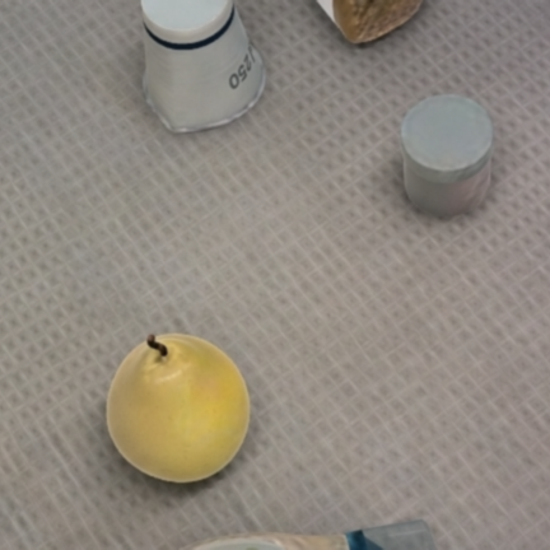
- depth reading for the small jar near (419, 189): 100.0 cm
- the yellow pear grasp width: 7.4 cm
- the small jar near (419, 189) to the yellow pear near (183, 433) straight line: 21.0 cm
